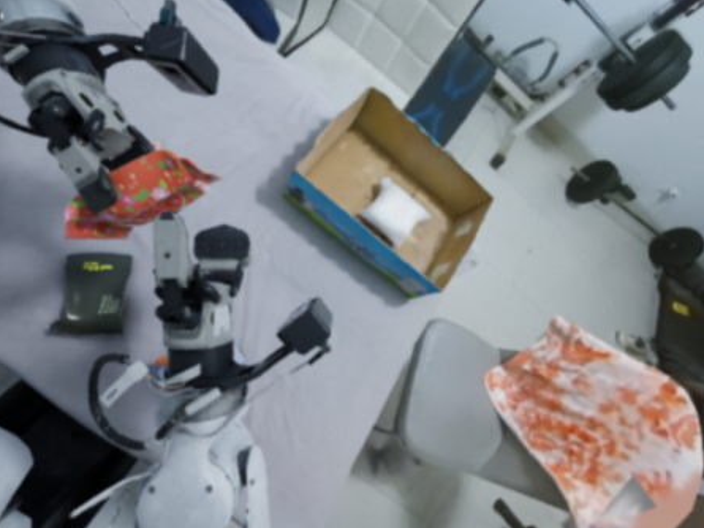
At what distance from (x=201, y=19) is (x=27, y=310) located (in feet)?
2.036

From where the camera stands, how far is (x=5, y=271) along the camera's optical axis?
464 mm

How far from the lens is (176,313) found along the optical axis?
0.257m

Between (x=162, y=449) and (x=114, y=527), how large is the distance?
17.68 inches

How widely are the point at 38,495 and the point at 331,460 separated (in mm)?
667

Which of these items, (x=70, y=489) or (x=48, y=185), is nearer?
(x=48, y=185)

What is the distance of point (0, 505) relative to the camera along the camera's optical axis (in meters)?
0.320

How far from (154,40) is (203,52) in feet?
0.133

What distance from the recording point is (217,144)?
0.639m

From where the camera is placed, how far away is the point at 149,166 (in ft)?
0.908

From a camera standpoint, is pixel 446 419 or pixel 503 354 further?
pixel 503 354

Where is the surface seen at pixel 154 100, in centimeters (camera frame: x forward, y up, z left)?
(61.7, 29.6, 35.8)

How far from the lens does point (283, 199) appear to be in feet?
2.166

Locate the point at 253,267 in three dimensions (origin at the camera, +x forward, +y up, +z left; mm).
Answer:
(598, -8, 173)

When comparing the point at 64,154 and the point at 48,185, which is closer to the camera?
the point at 64,154

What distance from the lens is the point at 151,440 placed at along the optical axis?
249 mm

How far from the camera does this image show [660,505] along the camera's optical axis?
2.392 feet

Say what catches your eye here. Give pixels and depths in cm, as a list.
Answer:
- white pouch (394,212): 68.3 cm
- red floral wipes pack (154,187): 28.0 cm
- black wipes pack (86,286): 48.6 cm
